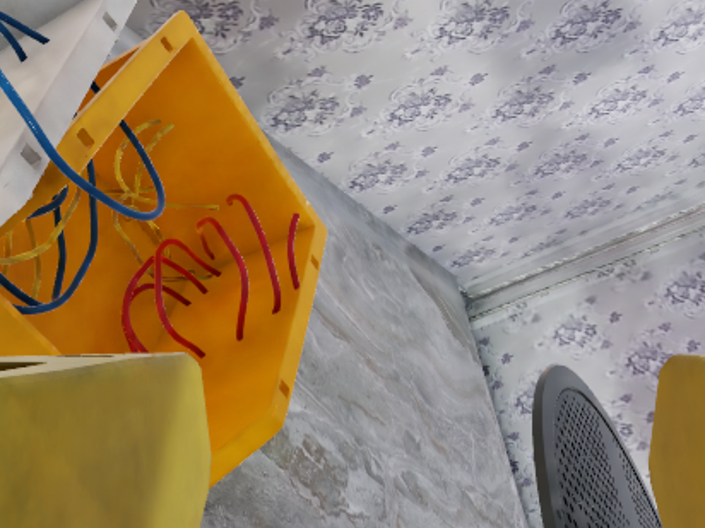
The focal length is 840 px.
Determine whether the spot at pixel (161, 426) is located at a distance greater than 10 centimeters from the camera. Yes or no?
no
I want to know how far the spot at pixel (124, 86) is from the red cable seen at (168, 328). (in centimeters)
Around 9.3 centimeters, point to point.
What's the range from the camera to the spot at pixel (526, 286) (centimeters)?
About 91.5 centimeters.
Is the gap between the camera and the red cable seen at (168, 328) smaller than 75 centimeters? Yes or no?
yes
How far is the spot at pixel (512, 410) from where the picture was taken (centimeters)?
92.2 centimeters, roughly.
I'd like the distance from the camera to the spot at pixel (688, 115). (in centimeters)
Close to 71.9 centimeters.
